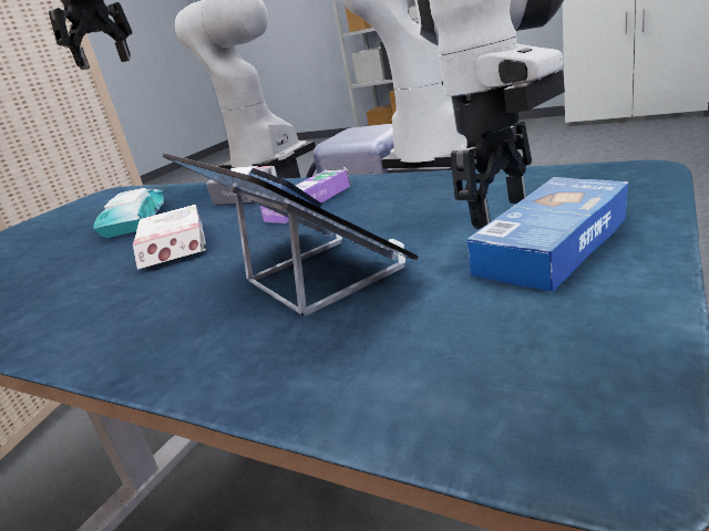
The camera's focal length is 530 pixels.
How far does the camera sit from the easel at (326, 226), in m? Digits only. 0.57
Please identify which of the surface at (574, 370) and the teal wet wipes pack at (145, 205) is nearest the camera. surface at (574, 370)
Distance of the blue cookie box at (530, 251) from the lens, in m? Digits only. 0.53
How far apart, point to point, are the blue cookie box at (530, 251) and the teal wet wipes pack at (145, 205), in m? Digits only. 0.81
